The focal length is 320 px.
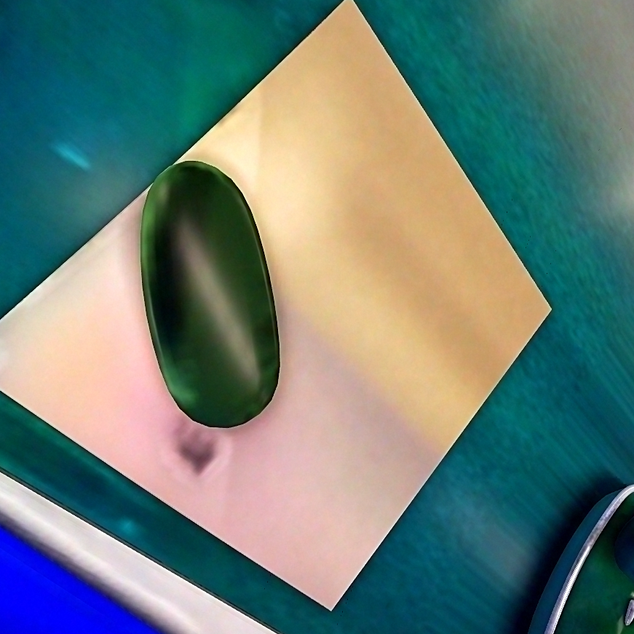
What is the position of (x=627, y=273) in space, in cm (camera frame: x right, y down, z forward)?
(23.2, -3.2, 23.5)

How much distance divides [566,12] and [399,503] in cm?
32.7

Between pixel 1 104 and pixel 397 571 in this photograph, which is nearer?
pixel 1 104

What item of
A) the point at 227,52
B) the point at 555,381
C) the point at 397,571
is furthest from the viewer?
the point at 555,381

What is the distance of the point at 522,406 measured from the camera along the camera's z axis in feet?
0.671

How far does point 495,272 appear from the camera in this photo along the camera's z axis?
18.9 cm

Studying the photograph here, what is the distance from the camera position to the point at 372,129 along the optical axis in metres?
0.166

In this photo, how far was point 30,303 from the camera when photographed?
0.124 meters

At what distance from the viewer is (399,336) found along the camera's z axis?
170mm

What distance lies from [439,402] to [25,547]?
0.192 metres

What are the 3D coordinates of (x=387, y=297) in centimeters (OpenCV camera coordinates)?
(3.7, -1.0, 16.8)

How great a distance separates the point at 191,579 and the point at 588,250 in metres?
0.308

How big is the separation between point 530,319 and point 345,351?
0.125 meters

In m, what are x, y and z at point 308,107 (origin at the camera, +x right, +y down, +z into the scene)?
(-0.003, -0.098, 0.157)

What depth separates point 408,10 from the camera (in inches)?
7.13

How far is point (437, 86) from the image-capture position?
18.6 centimetres

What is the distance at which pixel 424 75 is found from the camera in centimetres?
18.4

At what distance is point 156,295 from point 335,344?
81 mm

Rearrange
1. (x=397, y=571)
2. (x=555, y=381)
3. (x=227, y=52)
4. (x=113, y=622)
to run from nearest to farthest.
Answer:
(x=113, y=622)
(x=227, y=52)
(x=397, y=571)
(x=555, y=381)

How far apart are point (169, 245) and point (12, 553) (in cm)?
12.7

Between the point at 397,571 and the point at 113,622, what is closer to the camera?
the point at 113,622

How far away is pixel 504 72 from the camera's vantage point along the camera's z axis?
0.201m
